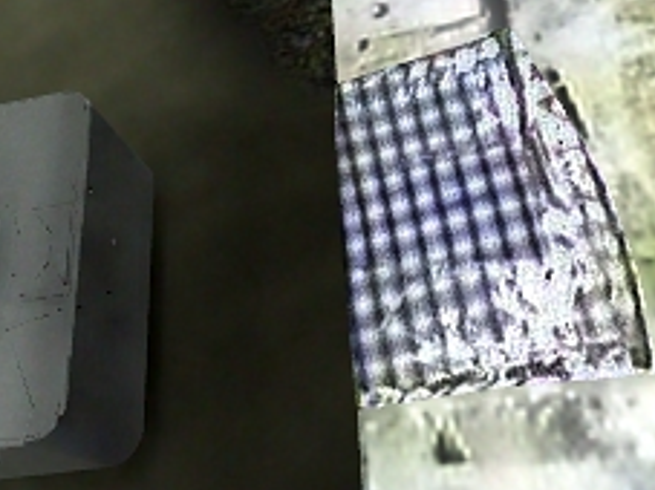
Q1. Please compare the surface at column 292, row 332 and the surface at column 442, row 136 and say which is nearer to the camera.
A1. surface at column 442, row 136

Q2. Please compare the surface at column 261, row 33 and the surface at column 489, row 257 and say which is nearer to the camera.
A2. surface at column 489, row 257

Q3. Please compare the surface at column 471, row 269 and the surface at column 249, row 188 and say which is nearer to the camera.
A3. surface at column 471, row 269

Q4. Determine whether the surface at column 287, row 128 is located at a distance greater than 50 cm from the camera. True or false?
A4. true

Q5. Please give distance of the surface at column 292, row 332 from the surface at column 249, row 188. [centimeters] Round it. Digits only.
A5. 28

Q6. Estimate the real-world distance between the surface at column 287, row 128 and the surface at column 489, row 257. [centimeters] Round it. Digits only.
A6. 103

